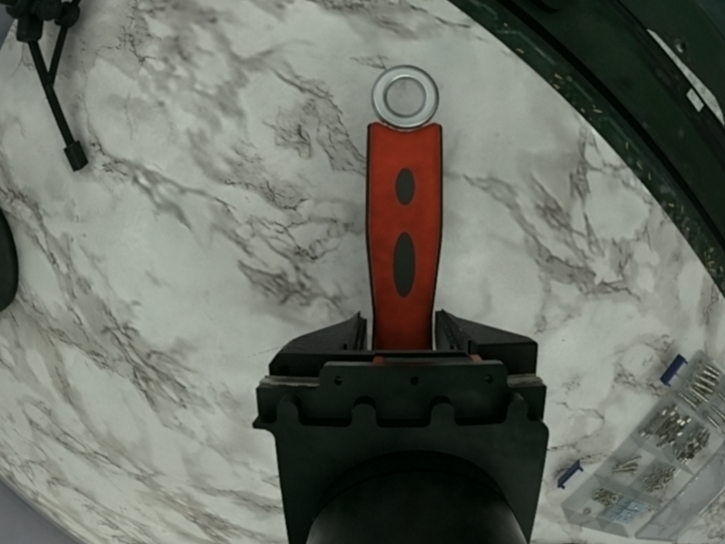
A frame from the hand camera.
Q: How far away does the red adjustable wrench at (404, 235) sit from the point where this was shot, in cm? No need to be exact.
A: 17
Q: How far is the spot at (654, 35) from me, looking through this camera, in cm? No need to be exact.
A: 19
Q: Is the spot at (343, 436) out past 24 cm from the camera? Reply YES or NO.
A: NO
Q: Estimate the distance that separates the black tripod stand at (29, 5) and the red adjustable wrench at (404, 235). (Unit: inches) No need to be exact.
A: 11
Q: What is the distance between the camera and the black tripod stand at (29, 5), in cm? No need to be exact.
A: 15
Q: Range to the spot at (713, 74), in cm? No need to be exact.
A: 19
